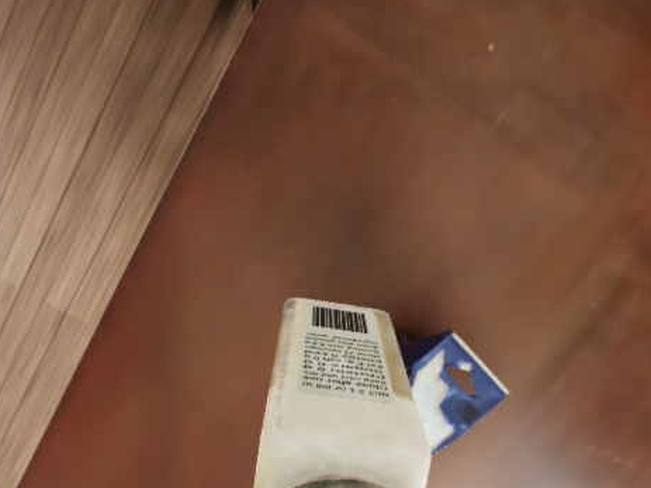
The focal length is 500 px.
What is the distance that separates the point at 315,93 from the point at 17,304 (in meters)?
1.150

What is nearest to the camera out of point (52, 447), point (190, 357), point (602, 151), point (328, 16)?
point (328, 16)

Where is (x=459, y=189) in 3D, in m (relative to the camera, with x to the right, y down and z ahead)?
(0.081, -0.033, 0.305)

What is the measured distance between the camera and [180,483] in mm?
373

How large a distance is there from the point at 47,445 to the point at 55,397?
1.015 meters

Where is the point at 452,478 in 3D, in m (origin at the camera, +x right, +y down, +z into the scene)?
(0.094, 0.175, 0.369)

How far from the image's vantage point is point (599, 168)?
30.0 centimetres

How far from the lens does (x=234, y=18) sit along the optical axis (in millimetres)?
977

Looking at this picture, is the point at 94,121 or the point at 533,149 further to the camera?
the point at 94,121

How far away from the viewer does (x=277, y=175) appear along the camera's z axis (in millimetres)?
303

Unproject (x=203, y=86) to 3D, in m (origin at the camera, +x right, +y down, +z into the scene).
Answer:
(-0.248, -0.318, 1.014)

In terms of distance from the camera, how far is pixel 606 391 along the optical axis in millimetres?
346

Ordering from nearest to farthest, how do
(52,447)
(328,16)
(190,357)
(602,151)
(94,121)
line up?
1. (328,16)
2. (602,151)
3. (190,357)
4. (52,447)
5. (94,121)

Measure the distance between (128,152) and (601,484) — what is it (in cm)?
99.5

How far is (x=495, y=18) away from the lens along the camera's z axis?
0.277 meters

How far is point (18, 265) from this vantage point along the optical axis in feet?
3.706

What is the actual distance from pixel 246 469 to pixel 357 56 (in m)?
0.296

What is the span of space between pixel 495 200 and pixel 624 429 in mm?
198

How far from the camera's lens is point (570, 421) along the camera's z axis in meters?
0.353

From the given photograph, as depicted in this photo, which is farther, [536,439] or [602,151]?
[536,439]

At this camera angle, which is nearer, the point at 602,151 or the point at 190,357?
the point at 602,151

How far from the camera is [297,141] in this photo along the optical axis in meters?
0.297

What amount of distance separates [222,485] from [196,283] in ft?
0.542
